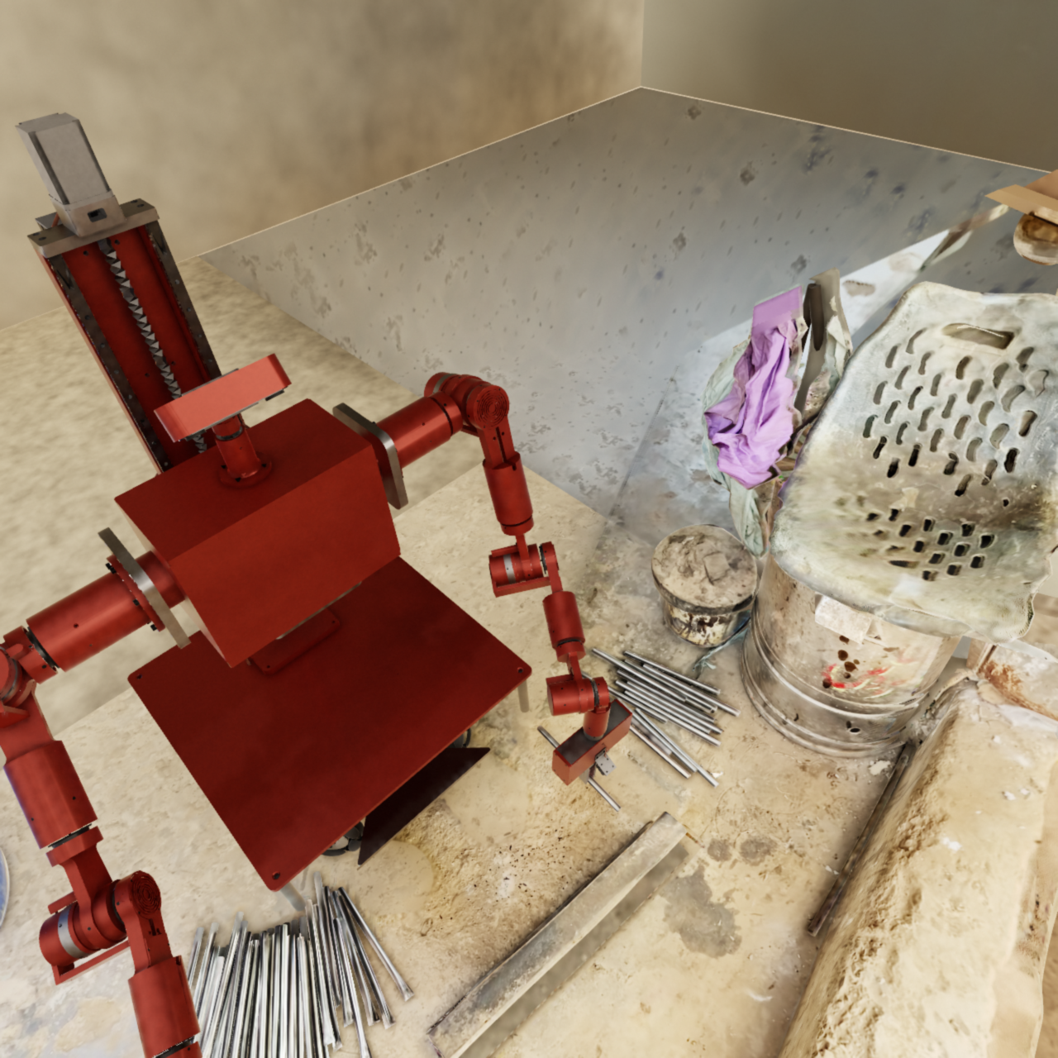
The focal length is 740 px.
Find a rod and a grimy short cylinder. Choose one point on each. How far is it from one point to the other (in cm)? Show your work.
Rod: at (357, 943), depth ~ 129.7 cm
Grimy short cylinder: at (713, 574), depth ~ 157.4 cm
Offset in the image plane ~ 93.8 cm
Depth offset = 157.4 - 129.7 = 27.7 cm
Distance = sqrt(offset in the image plane**2 + depth offset**2) = sqrt(93.8**2 + 27.7**2) = 97.8 cm
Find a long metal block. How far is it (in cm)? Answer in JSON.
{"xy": [597, 909], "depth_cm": 124.1}
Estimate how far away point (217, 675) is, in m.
1.426
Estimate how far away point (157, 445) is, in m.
1.073
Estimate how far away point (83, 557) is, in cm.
205.5
